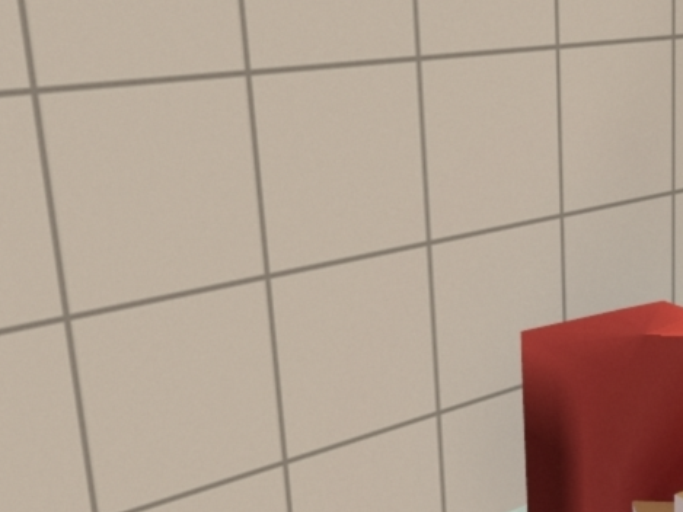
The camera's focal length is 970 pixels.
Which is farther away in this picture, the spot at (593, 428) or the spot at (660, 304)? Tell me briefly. Probably the spot at (660, 304).
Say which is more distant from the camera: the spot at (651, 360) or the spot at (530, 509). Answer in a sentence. The more distant is the spot at (530, 509).
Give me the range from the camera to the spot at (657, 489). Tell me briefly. Approximately 103.2 cm.
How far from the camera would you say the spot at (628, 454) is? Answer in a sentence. It's roughly 100.8 cm from the lens.
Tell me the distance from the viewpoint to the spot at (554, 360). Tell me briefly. Roughly 109.9 cm from the viewpoint.
